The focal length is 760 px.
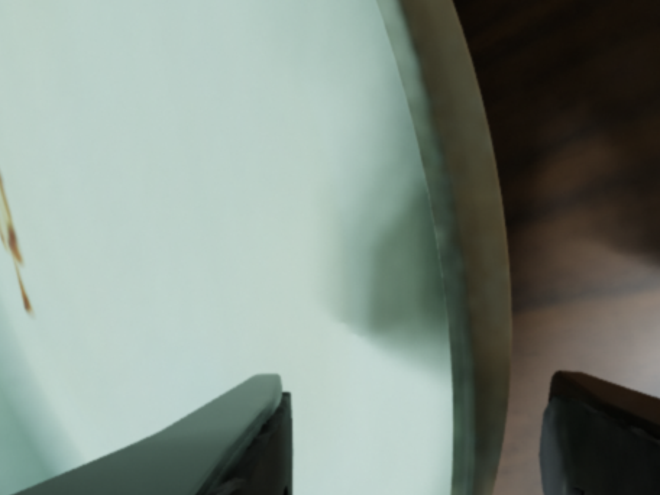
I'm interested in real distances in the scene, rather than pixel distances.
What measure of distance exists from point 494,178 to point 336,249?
0.102 ft

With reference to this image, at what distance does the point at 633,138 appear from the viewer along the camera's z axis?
0.347ft

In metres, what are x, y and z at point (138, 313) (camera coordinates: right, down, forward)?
(-0.037, 0.013, 0.145)

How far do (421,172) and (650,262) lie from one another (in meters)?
0.042

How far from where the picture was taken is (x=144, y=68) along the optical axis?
4.78 inches

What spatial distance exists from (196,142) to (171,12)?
0.019 m

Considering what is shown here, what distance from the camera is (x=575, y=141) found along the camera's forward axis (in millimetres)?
111

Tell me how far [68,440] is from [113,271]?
68mm

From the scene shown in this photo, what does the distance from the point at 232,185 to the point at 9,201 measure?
0.086 m

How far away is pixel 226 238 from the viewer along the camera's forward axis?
0.117m

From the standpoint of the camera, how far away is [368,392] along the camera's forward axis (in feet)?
0.338

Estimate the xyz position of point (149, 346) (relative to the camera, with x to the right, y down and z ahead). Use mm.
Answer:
(-35, 19, 145)

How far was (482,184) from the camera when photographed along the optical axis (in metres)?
0.070

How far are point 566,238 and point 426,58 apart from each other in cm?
6.2

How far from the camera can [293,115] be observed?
0.100m

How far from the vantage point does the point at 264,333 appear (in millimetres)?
117

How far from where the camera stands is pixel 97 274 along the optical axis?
0.501ft

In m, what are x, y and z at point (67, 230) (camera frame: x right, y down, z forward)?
(-0.054, -0.003, 0.157)
